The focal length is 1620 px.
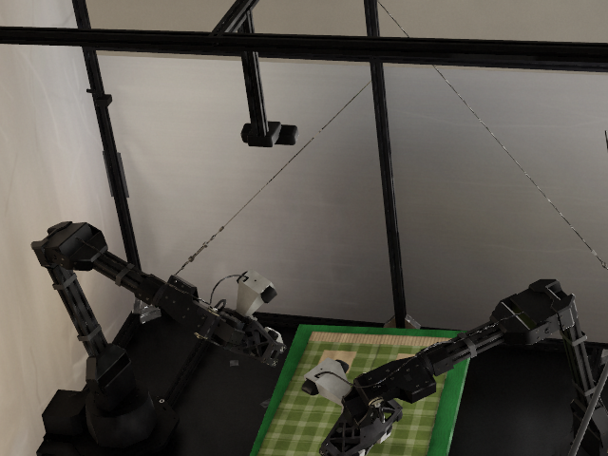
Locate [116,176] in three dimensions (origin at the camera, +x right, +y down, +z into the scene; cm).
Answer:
(-39.0, -10.8, 337.6)

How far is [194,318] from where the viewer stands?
2.882 meters

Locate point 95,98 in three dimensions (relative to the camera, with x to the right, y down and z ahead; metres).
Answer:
(-0.422, -0.263, 3.287)

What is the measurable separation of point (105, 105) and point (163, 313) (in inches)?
20.25

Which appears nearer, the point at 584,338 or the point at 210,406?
the point at 584,338

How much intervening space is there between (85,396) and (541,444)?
89.4 centimetres

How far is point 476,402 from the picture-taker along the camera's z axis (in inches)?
124.61

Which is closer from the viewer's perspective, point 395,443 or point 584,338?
point 584,338

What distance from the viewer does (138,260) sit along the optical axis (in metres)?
3.496

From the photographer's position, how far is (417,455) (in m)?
2.926

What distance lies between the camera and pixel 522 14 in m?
4.099

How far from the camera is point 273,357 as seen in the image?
2957mm

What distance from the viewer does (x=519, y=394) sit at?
3.170 metres

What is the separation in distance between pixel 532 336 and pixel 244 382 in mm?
865

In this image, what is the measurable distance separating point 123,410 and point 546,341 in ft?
2.841

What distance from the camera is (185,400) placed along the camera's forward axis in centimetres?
327.4
